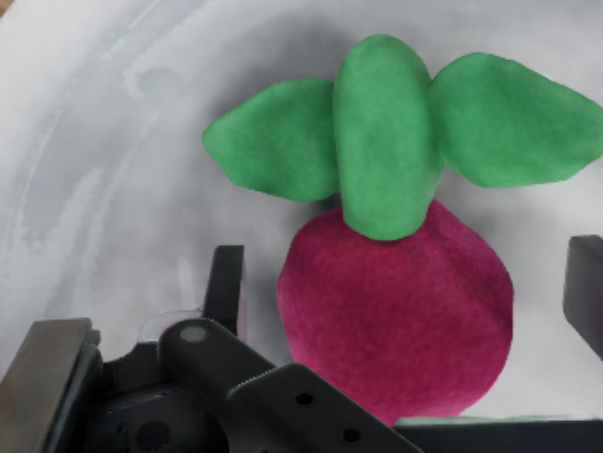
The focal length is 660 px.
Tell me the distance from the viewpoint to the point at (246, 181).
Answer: 16.4 centimeters, roughly.
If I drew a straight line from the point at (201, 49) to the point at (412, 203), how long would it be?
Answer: ~5.9 centimeters
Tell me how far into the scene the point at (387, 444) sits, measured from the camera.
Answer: 8.4 centimeters from the camera.
